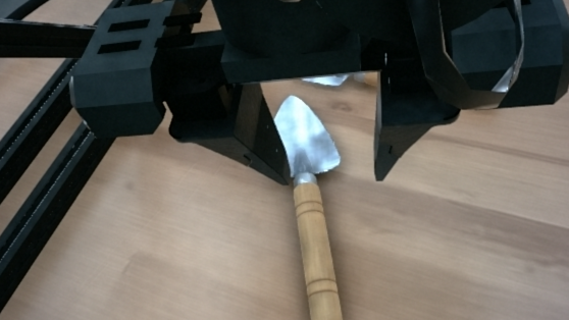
### If I'm looking through this camera, how far away is the garden trowel located at column 295, row 121, in cm? Reply in plain English.
Around 38.6 cm.

### If I'm looking through this camera, how far away is the surface at column 499, row 300, in cm? Reply in plain English.
Around 29.5 cm.

### If I'm looking through this camera, how far away is the surface at column 98, row 191, in cm? Reply in plain English.
Around 38.4 cm.

### If I'm looking through this camera, how far away is the surface at column 5, row 271, in cm? Reply in plain English.
Around 33.6 cm.

### If I'm looking through this camera, how far away is the surface at column 434, row 224, in cm? Reply in plain English.
Around 32.6 cm.

### If I'm looking through this camera, how far away is the surface at column 546, row 197, in cm? Reply in plain English.
Around 32.5 cm.

### Tell me how far into the scene the surface at column 536, row 256 sits, measured from the camera. Give it in cm. Reply in plain English.
Depth: 30.5 cm.

